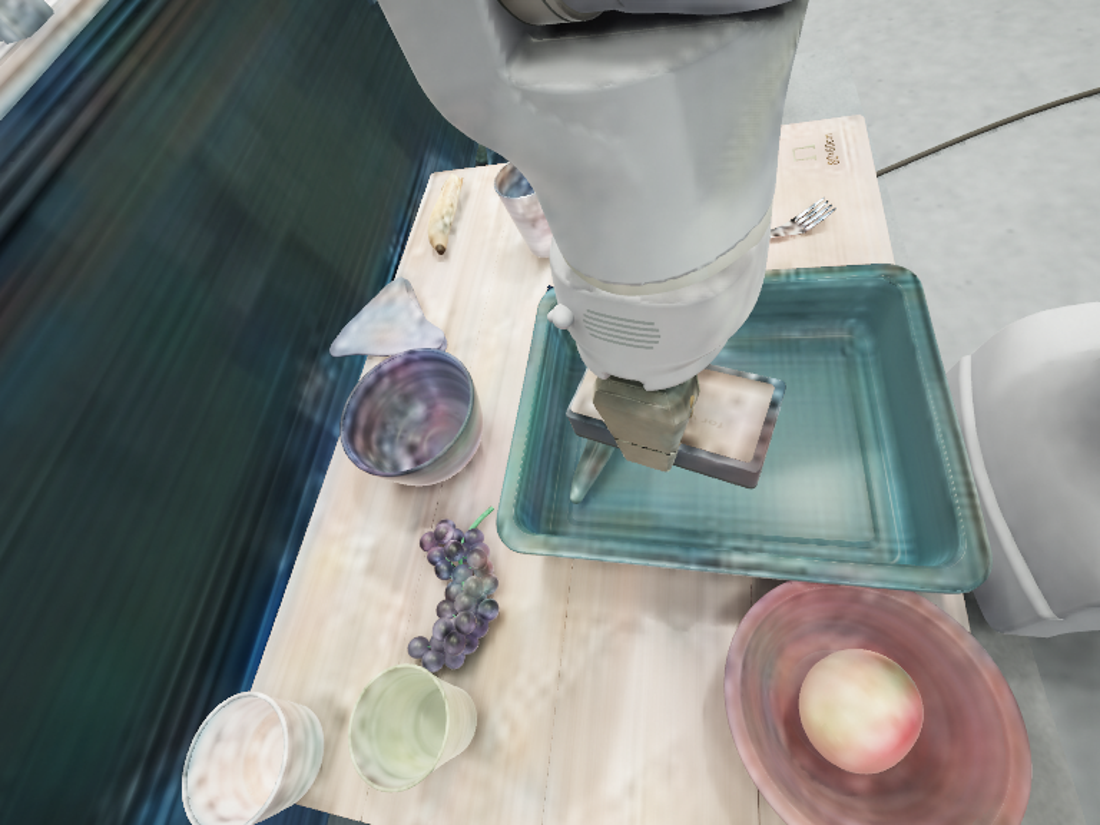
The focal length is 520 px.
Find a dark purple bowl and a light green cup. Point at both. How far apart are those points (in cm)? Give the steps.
Dark purple bowl: at (426, 416), depth ~ 57.8 cm
Light green cup: at (386, 736), depth ~ 39.9 cm
Offset across the image ~ 24.3 cm
Depth offset = 57.8 - 39.9 = 17.9 cm
Total distance = sqrt(offset across the image**2 + depth offset**2) = sqrt(24.3**2 + 17.9**2) = 30.2 cm
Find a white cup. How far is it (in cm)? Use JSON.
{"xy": [264, 777], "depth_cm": 45.2}
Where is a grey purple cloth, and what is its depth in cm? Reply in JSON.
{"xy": [380, 334], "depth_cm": 66.4}
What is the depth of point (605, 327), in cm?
20.4
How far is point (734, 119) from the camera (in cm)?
13.0
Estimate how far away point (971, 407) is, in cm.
72.8
